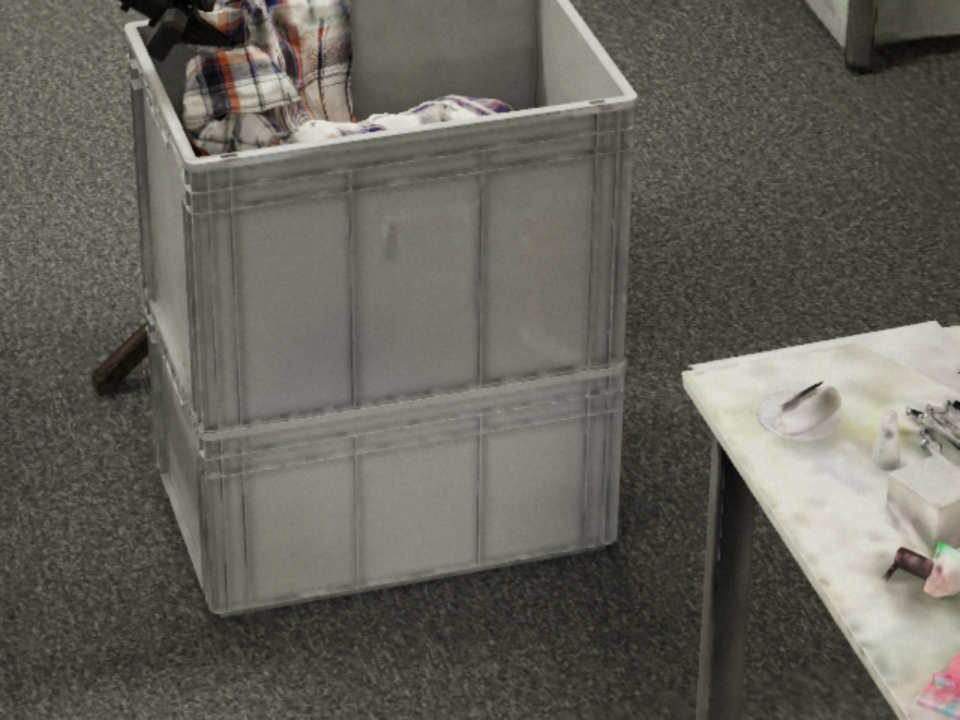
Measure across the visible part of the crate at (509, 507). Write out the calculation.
Physical span ~ 68.8 cm
Edges: (154, 451), (620, 475)
Apparent span = sqrt((620 - 154)**2 + (475 - 451)**2) = 467 px
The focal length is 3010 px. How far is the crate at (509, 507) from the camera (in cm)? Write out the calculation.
Depth = focal length * physical span / apparent span = 3010 * 68.8 / 467 = 443.4 cm
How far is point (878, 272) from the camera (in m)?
4.925
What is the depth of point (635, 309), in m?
4.825
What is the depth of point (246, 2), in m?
4.068
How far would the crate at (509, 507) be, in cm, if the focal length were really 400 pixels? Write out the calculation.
Depth = focal length * physical span / apparent span = 400 * 68.8 / 467 = 58.9 cm
